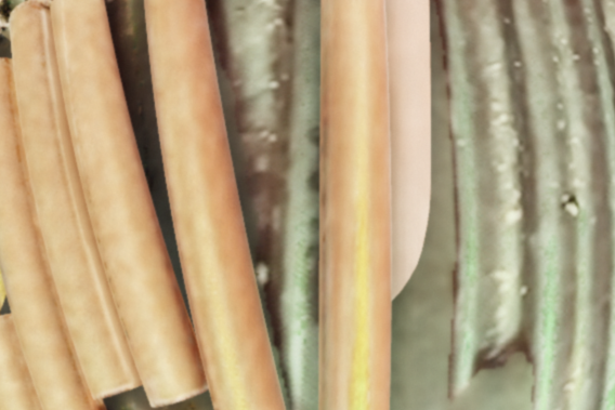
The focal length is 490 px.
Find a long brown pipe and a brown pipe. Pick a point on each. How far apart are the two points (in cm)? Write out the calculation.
Long brown pipe: pixel (340, 389), depth ~ 12.1 cm
Brown pipe: pixel (87, 274), depth ~ 12.4 cm
Difference across the image ~ 7.6 cm
Depth difference = 12.4 - 12.1 = 0.3 cm
Straight-line distance = sqrt(difference across the image**2 + depth difference**2) = sqrt(7.6**2 + 0.3**2) = 7.6 cm
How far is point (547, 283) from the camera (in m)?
0.138
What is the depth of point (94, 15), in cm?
13.2
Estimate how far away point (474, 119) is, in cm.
14.2
